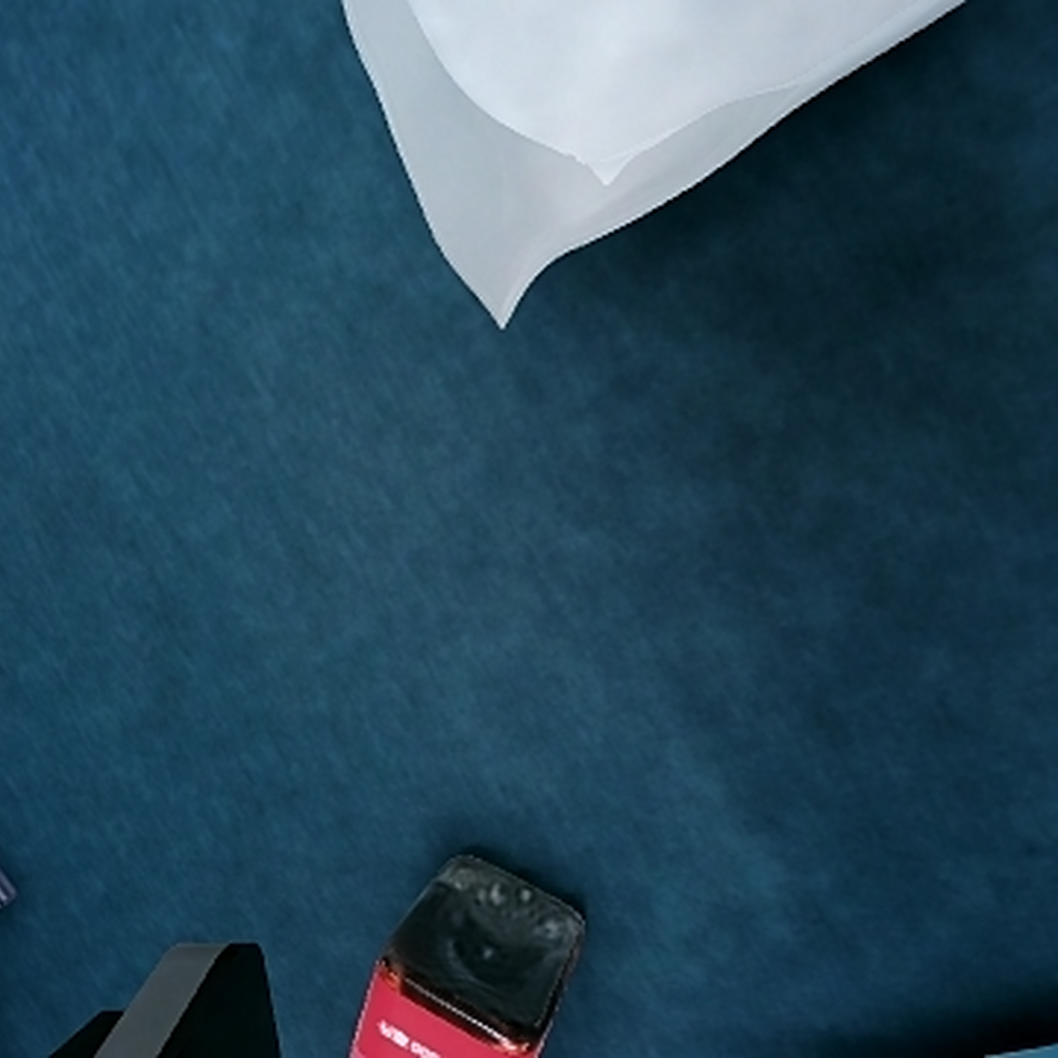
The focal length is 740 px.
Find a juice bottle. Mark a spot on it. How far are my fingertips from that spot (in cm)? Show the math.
Where the fingertips would meet: pixel (684, 958), depth: about 8.0 cm
Juice bottle: pixel (445, 983), depth: about 22.0 cm
Ahead = object depth - fingertip depth = 22.0 - 8.0 = 14.0 cm
Right of the fingertips: about -5.8 cm
Down from the fingertips: about 8.9 cm
Distance = sqrt(ahead^2 + right^2 + down^2) = sqrt(14.0^2 + (-5.8)^2 + 8.9^2) = 17.6 cm
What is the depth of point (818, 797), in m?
0.229
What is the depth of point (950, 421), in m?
0.195
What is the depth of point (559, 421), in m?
0.225
